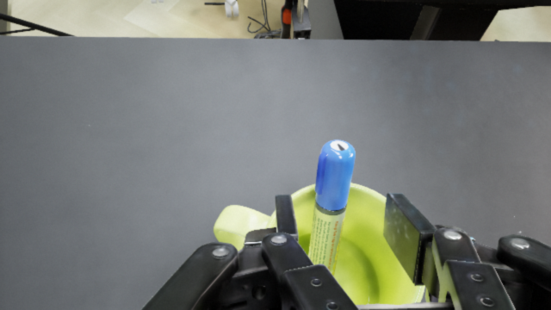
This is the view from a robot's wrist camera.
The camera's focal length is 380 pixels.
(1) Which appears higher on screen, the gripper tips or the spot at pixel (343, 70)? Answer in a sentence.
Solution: In the frame, the spot at pixel (343, 70) appears higher than the gripper tips.
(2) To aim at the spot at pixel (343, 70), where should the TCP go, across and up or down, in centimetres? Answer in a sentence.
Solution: For a straight-on approach to the spot at pixel (343, 70), shift the end effector 5.0 centimetres to the right and 3.9 centimetres up.
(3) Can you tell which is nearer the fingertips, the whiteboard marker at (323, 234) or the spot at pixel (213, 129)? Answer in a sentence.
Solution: If you compare the whiteboard marker at (323, 234) and the spot at pixel (213, 129), the one nearest the gripper jaws is the whiteboard marker at (323, 234).
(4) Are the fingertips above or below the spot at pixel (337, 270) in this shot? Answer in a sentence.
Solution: In the shot, the fingertips are above the spot at pixel (337, 270).
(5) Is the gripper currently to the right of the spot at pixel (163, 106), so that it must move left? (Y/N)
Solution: Y
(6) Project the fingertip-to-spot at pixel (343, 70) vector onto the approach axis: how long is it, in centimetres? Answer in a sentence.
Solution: Measured along the approach axis, the fingertips are short of the spot at pixel (343, 70) by 24.1 centimetres.
